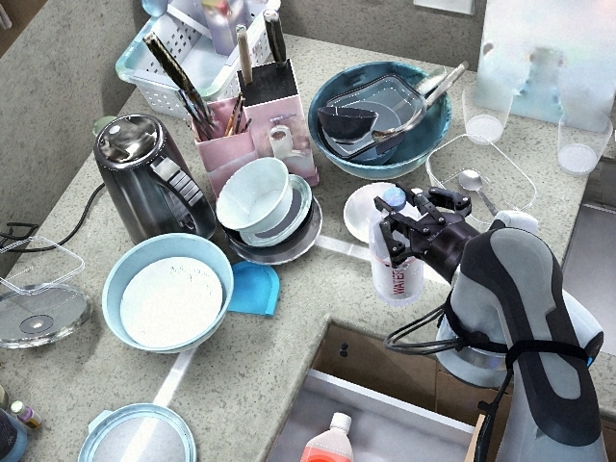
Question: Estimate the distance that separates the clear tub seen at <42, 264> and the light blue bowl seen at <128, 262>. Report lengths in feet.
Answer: 0.7

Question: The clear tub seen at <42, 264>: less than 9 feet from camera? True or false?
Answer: true

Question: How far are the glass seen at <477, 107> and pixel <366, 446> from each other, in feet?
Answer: 2.2

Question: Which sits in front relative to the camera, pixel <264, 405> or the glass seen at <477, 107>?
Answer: pixel <264, 405>

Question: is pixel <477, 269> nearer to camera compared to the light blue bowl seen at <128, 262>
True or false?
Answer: true

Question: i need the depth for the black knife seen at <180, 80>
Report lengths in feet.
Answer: 4.5

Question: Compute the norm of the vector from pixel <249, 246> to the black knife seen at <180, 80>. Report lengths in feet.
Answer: 1.0

